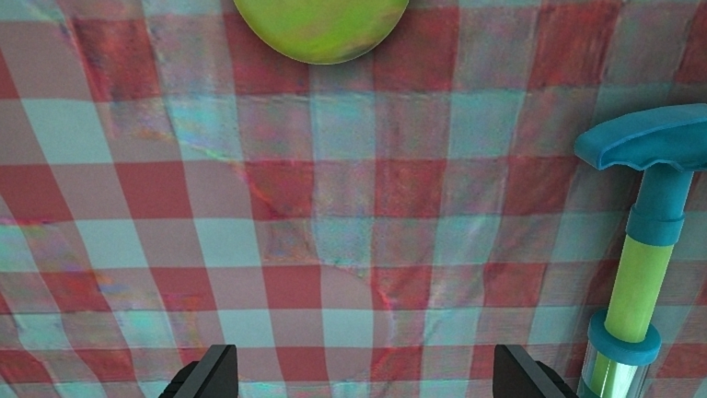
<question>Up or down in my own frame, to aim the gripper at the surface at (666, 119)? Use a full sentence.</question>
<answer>In the gripper's frame, the vertical direction toward the surface at (666, 119) is up.</answer>
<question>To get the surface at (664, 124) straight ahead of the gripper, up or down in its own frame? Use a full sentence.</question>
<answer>In the gripper's own frame, pointing straight at the surface at (664, 124) requires the gripper to move up.</answer>
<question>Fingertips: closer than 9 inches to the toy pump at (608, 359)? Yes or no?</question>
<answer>Yes.</answer>
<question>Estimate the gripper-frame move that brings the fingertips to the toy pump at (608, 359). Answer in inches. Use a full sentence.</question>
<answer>The fingertips will meet the toy pump at (608, 359) after a gripper-frame move of 5.2 inches to the right, 1.5 inches down and 2.6 inches forward.</answer>
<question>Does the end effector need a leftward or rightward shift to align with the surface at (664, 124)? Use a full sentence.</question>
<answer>The lateral correction needed for the surface at (664, 124) is to the right.</answer>
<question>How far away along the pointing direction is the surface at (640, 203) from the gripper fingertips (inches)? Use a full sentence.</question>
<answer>The along-axis distance from the fingertips to the surface at (640, 203) works out to 1.7 inches.</answer>
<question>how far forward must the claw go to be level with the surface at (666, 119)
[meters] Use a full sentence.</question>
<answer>To be level with the surface at (666, 119), the gripper must still advance 0.025 meters.</answer>
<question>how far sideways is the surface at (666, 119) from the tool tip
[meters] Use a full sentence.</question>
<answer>To be in line with the surface at (666, 119), the fingertips should slide 0.117 meters to the right.</answer>
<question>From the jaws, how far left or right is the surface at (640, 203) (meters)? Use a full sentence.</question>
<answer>Measured sideways from the fingers, the position of the surface at (640, 203) is 0.124 meters to the right.</answer>
